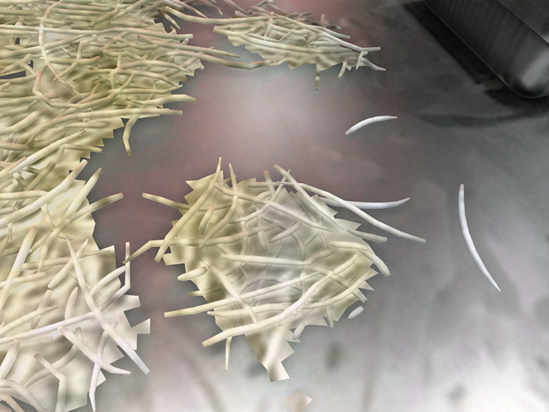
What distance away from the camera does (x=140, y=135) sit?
0.250m

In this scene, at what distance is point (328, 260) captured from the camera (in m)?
0.211

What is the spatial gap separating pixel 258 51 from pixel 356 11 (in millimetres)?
115

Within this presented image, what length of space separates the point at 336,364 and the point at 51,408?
110mm

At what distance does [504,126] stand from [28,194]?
0.941 ft

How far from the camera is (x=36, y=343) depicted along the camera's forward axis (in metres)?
0.171

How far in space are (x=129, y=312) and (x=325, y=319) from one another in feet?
0.277

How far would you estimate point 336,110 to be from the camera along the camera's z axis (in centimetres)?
28.6

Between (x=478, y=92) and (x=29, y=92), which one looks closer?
(x=29, y=92)

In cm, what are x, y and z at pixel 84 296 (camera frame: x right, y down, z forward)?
(-7.9, 3.8, 18.5)

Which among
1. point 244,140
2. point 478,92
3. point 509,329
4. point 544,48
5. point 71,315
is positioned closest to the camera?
point 71,315

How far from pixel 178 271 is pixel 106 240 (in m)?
0.037

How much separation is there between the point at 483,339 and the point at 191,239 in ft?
0.456

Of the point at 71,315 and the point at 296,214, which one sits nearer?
the point at 71,315

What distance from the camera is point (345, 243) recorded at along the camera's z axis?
0.211 m

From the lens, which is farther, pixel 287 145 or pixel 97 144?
pixel 287 145

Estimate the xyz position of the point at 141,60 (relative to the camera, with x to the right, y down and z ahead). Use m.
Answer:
(-0.080, -0.087, 0.268)

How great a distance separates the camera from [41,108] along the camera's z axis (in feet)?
0.786

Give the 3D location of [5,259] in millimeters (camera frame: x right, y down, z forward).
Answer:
(-114, 23, 189)

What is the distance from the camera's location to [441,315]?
0.207 metres

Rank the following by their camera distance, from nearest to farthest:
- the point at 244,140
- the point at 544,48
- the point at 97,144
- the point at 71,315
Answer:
the point at 71,315
the point at 97,144
the point at 244,140
the point at 544,48

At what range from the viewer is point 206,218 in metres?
0.203

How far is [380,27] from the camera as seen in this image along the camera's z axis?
356mm
